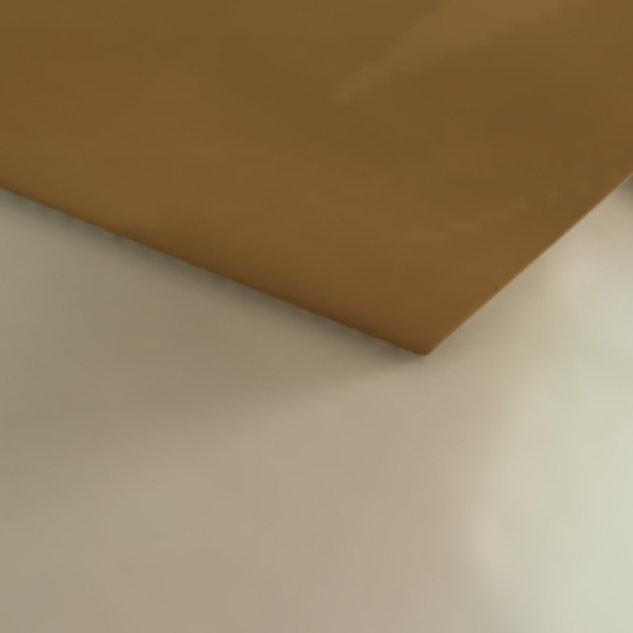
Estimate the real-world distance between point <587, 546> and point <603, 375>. 3.7cm.
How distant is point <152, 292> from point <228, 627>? 6.0cm.
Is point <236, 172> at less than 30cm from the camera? Yep.
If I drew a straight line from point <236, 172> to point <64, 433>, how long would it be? 5.0cm.
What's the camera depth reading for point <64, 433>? 15.2cm.
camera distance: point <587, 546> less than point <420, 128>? Nope.
